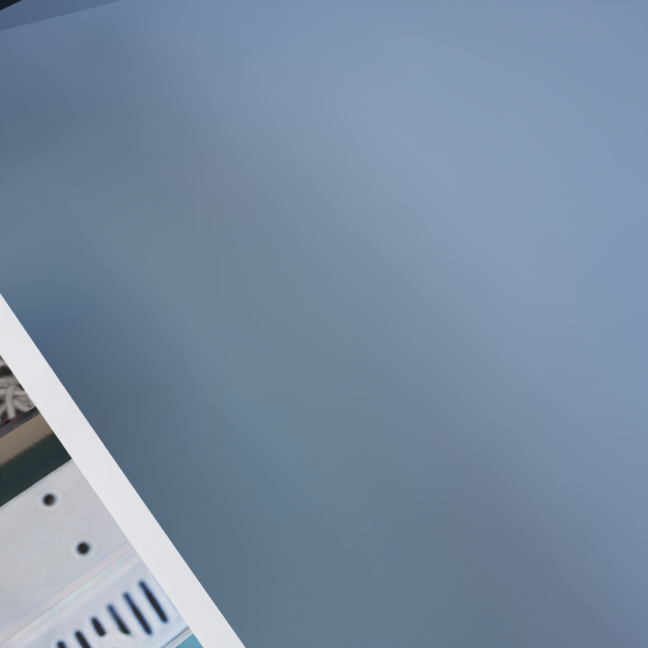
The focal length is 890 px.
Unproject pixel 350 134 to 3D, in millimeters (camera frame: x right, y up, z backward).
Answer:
(6, 43, -203)

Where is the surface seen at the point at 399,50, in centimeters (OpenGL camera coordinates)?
(1.8, 6.6, -21.4)

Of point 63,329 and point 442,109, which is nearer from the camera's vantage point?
point 63,329

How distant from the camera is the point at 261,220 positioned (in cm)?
19.2

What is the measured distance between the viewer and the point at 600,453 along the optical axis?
17.9cm

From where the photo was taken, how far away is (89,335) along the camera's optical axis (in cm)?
17.8

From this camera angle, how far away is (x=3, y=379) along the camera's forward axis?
798 mm

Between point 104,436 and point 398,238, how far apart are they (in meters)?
0.07

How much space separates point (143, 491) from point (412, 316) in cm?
6.5

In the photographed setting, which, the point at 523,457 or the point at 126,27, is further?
the point at 126,27

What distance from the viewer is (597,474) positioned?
17.7 cm

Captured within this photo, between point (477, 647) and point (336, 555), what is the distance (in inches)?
1.20

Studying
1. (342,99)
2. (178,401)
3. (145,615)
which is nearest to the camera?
(178,401)

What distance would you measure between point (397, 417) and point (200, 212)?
0.06 metres

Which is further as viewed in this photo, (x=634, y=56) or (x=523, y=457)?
(x=634, y=56)

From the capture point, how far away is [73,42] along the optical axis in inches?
8.11

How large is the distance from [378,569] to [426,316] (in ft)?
0.17

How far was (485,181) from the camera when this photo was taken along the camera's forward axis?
0.20m

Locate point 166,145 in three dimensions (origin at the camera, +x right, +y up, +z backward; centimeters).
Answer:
(-3.5, 4.0, -19.8)

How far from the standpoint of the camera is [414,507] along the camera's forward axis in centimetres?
17.1

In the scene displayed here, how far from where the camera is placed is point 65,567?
578mm

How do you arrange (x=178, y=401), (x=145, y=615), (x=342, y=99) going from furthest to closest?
(x=145, y=615) > (x=342, y=99) > (x=178, y=401)

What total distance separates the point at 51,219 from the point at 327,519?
85 mm
